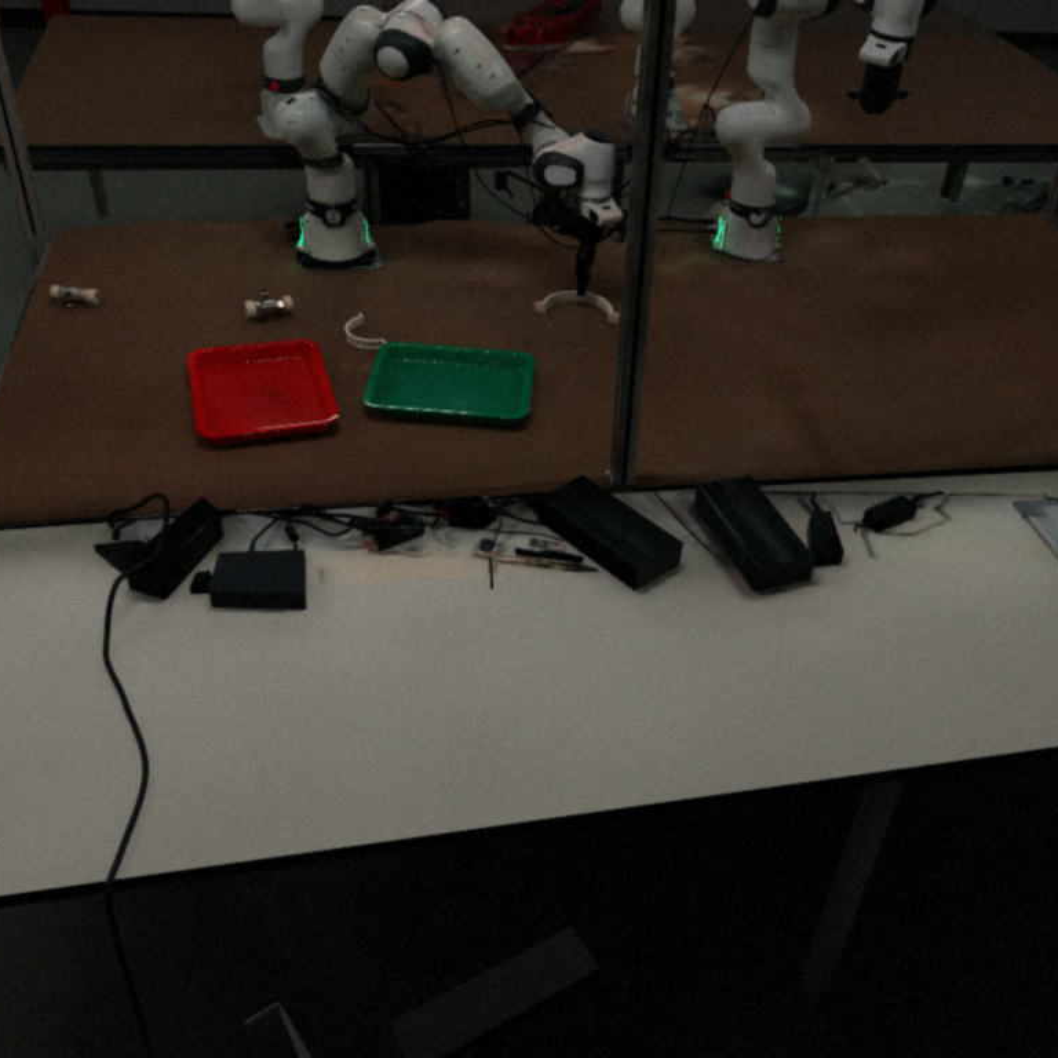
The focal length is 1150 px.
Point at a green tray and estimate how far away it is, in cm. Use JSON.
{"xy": [451, 382], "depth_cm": 243.6}
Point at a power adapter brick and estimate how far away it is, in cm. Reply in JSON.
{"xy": [189, 548], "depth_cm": 189.5}
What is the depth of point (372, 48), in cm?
241.3
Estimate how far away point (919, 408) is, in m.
2.525
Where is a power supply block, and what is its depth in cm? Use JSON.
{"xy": [628, 537], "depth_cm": 200.4}
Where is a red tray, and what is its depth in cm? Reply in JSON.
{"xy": [237, 379], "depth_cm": 237.4}
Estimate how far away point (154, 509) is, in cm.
203.4
